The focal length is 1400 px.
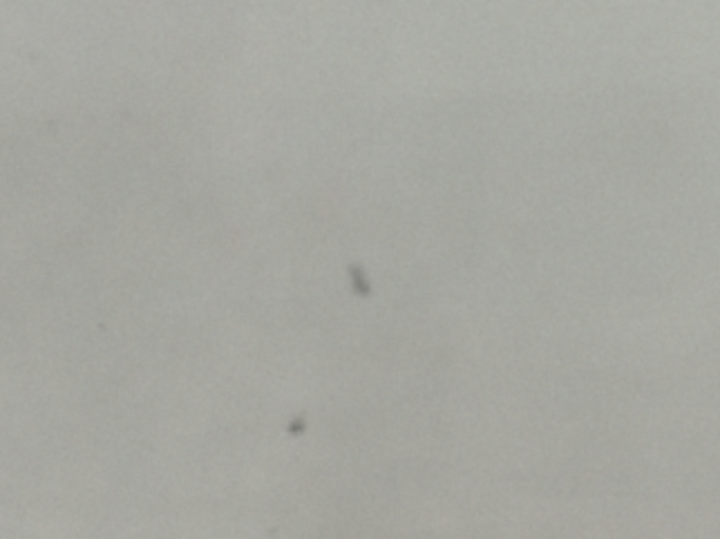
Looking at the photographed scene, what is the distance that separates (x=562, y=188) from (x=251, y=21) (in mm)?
27

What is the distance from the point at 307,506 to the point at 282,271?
1.8 centimetres

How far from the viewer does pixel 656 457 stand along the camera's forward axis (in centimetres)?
10.7

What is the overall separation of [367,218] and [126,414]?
2.4 cm

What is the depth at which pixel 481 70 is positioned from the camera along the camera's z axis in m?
0.109

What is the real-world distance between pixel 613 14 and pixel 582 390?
29 millimetres

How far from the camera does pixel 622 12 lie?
0.109 metres

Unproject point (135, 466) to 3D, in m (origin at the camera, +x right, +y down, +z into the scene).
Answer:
(-0.017, 0.015, 0.108)

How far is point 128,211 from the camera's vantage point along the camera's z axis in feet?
0.357

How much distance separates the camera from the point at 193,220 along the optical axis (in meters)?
0.109

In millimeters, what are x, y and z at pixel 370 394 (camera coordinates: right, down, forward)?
(1, 10, 108)

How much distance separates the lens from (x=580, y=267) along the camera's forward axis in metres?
0.108

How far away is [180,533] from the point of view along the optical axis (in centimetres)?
10.8

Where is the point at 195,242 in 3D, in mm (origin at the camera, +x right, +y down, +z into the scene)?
(-13, -2, 109)

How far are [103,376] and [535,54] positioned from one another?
0.137ft

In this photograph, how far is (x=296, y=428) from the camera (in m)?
0.108

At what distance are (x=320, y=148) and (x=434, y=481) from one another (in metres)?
0.027

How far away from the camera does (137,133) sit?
0.357 feet
